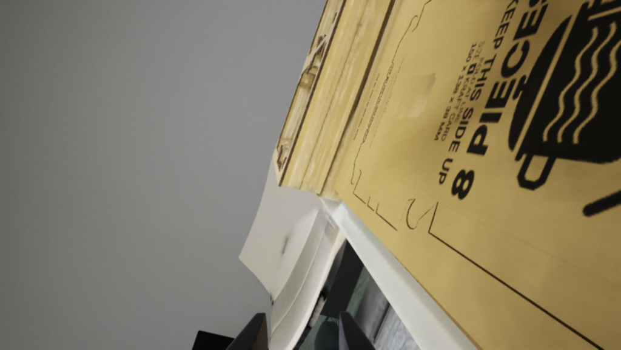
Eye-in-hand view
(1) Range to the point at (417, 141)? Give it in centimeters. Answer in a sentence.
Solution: I'd say 28.3 cm.
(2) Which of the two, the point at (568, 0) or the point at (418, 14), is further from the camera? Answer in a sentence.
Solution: The point at (418, 14) is farther.
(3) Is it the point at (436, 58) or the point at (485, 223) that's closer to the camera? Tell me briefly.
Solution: The point at (485, 223).
